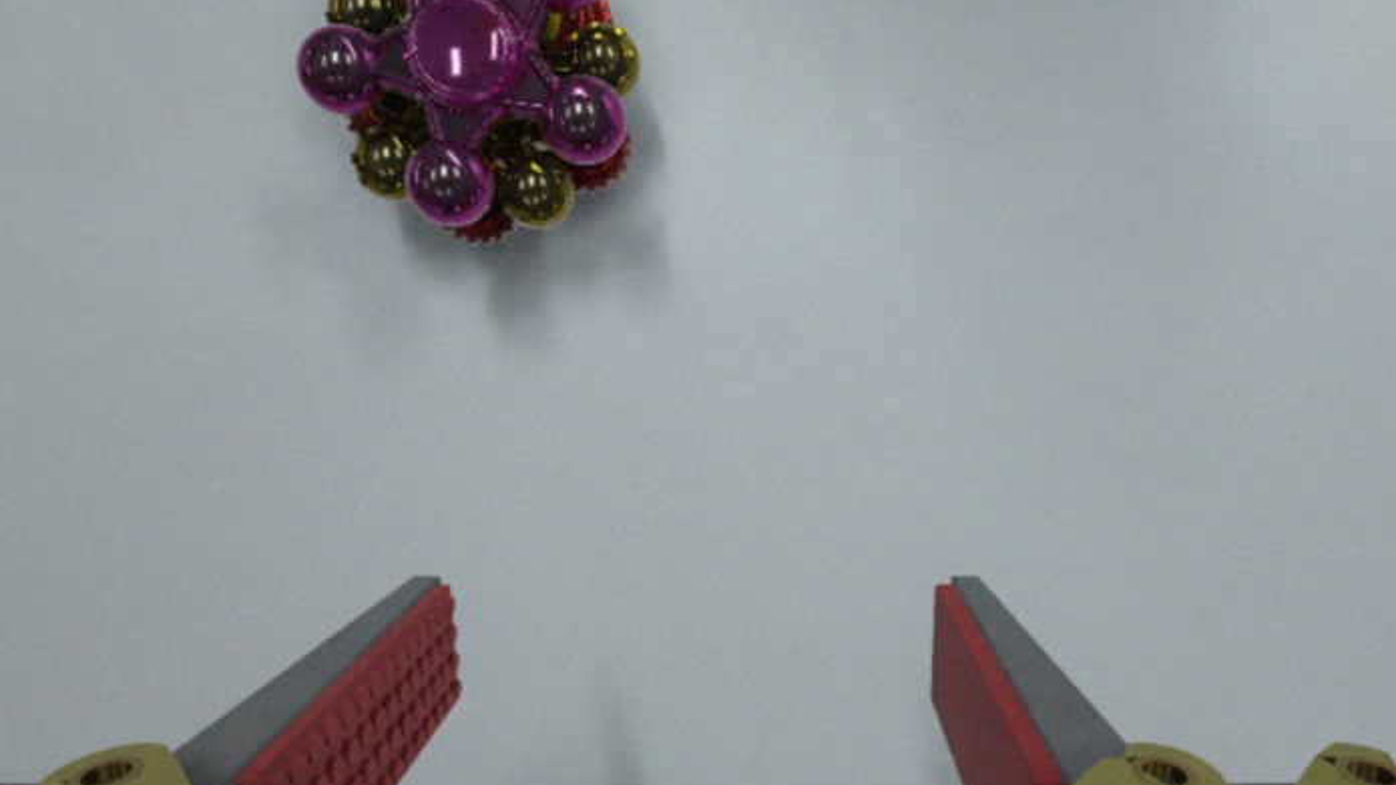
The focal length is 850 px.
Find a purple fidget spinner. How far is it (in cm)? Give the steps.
Position in the image: (489, 61)
Edges: (313, 31), (618, 97)
Size in pixels = sqrt((618 - 313)^2 + (97 - 31)^2) = 312 px
Real size ≈ 6.8 cm
Depth = focal length * real size / size in pixels = 850 * 6.8 / 312 = 18.5 cm
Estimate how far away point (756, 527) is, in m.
0.24
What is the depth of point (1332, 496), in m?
0.25
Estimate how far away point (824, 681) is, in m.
0.25
